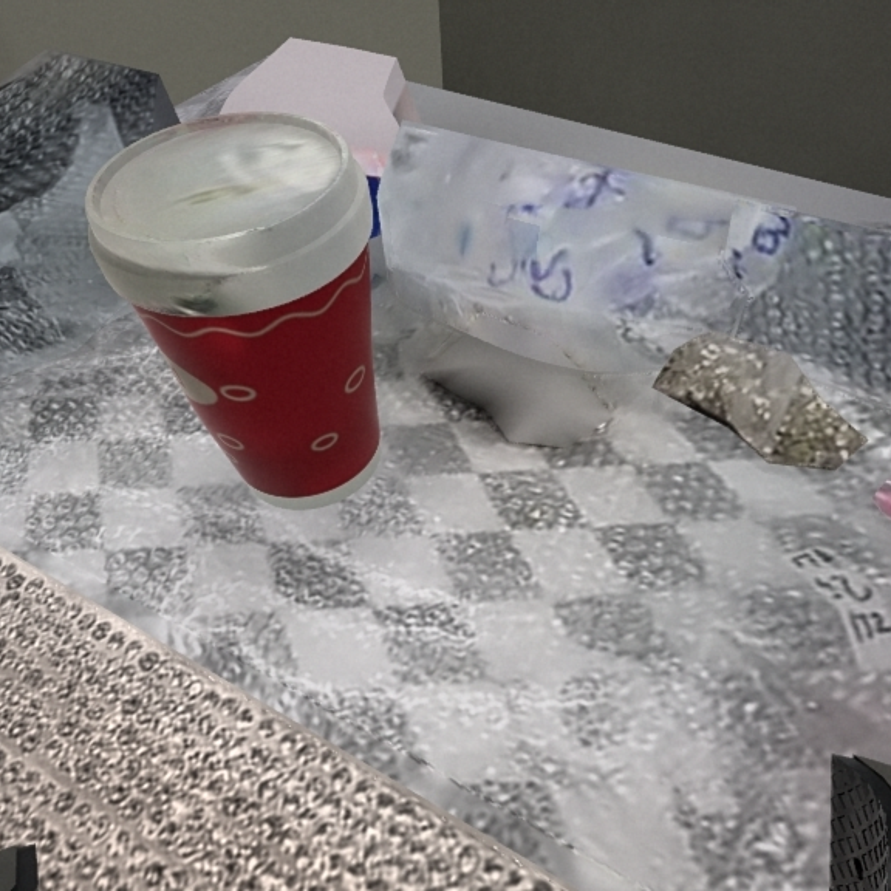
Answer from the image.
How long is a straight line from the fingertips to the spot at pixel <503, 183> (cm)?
26.1cm
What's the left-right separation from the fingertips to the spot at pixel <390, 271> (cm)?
Left: 3.2cm
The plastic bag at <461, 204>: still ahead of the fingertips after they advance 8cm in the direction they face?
Yep
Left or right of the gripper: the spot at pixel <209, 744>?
Left
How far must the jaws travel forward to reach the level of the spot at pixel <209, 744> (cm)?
7.4cm
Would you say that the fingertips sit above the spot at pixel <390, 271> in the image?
Nope
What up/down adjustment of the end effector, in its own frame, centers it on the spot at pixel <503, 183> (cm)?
Up: 18.2cm
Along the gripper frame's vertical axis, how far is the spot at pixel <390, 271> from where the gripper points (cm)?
Up: 15.8cm
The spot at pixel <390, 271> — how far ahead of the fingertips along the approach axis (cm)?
25.0cm
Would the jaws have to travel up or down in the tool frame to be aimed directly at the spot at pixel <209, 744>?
Down
